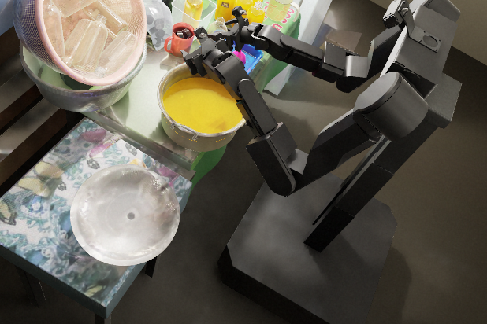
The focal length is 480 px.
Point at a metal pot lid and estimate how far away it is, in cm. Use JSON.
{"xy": [116, 216], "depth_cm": 122.6}
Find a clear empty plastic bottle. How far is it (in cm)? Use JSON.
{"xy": [112, 60], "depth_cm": 130.8}
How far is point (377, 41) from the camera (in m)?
1.45
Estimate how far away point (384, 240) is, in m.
2.05
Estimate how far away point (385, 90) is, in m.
1.02
